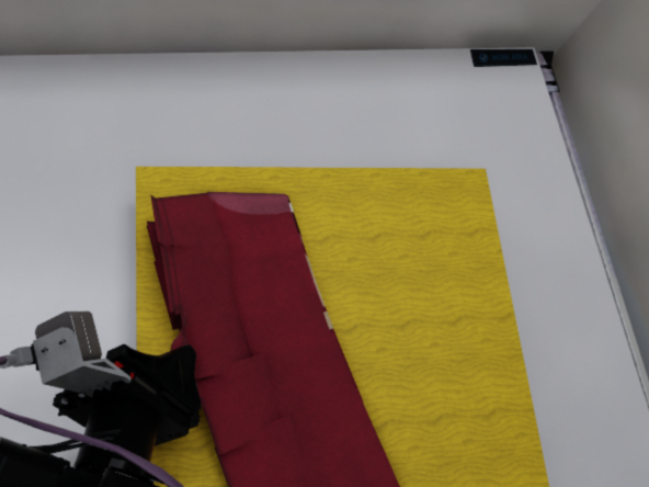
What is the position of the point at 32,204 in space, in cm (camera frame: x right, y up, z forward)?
(-35.7, 4.8, 82.5)

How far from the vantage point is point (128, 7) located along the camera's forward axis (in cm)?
83.9

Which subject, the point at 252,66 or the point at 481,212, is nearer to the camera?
the point at 481,212

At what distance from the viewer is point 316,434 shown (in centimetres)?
72.5

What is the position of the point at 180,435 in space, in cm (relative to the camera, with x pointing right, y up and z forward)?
(-12.7, -16.8, 60.7)

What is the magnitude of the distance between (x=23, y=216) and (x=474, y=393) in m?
0.568

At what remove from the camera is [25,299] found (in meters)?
0.788

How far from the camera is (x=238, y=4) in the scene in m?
0.874

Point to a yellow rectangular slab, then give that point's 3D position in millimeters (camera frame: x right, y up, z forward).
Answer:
[460, 371], at (153, -143, 796)

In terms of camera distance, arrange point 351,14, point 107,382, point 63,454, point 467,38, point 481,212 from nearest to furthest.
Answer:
1. point 107,382
2. point 63,454
3. point 481,212
4. point 351,14
5. point 467,38

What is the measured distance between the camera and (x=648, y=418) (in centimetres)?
93.1

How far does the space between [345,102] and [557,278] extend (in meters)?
0.380

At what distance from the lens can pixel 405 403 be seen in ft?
2.522

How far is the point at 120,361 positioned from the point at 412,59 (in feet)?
2.203

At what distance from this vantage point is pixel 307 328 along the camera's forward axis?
0.760 m

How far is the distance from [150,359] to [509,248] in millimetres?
555

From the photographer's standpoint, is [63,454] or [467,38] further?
[467,38]

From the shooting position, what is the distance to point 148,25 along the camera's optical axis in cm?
87.9
